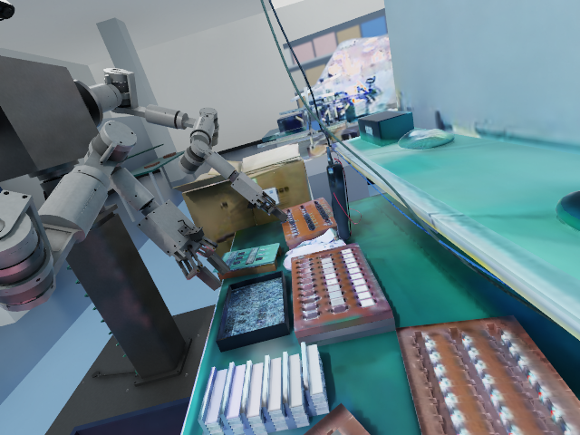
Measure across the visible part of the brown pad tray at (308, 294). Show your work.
Real size: about 18.6 cm
Edge pixels: (292, 297), (376, 279)
Apparent size = sqrt((376 - 292)^2 + (297 - 279)^2) = 86 px
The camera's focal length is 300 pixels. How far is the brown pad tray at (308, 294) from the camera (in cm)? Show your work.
Distance = focal length * real size / apparent size = 300 * 18.6 / 86 = 64.9 cm
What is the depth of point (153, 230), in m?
0.61
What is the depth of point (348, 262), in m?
0.73
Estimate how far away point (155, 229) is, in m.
0.61
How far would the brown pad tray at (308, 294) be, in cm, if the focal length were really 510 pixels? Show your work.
Distance = focal length * real size / apparent size = 510 * 18.6 / 86 = 110.3 cm
